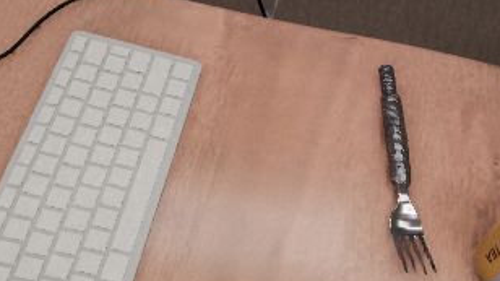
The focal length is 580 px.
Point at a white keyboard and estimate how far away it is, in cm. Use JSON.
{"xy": [122, 95], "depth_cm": 47.5}
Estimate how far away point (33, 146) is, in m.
0.440
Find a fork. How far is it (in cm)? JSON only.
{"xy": [409, 226], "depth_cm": 46.2}
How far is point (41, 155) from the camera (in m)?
0.438
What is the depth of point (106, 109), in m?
0.468
